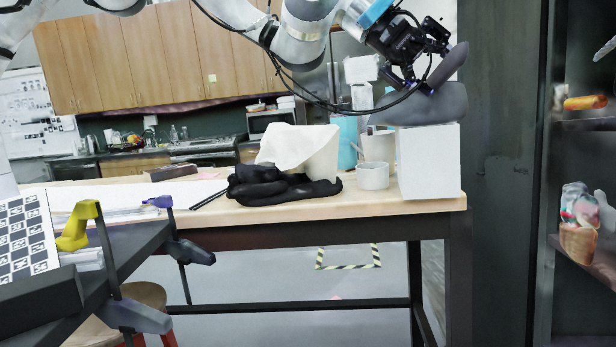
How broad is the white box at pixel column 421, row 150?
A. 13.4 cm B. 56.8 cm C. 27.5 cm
A
